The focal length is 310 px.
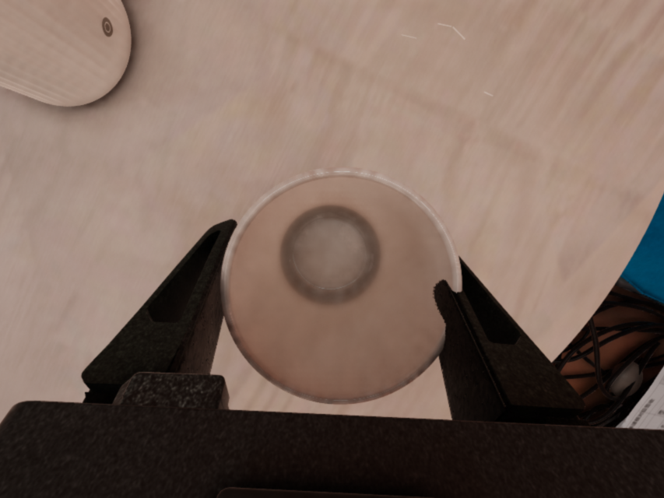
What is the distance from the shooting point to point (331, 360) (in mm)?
120

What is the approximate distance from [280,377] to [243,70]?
0.640ft

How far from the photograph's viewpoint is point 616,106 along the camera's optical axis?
0.219m

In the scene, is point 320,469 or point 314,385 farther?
point 314,385

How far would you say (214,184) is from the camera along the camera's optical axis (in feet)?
0.693

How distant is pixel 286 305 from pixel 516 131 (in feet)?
0.633

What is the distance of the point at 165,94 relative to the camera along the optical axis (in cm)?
20.3

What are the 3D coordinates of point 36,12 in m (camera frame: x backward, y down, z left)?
(-0.132, -0.104, 0.131)

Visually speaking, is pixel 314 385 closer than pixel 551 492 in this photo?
No

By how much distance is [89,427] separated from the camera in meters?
0.046

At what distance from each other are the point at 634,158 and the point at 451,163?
0.408 ft

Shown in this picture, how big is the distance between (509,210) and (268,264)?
0.175 metres

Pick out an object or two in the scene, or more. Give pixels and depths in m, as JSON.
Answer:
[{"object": "white cup without handle", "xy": [299, 279], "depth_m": 0.190}]

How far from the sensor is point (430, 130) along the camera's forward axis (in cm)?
21.5

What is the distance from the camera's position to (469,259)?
227 millimetres

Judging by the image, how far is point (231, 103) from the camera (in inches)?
8.10

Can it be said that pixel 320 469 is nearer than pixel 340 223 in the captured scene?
Yes

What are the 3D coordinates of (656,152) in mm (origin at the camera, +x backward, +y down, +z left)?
(-224, -65, -220)
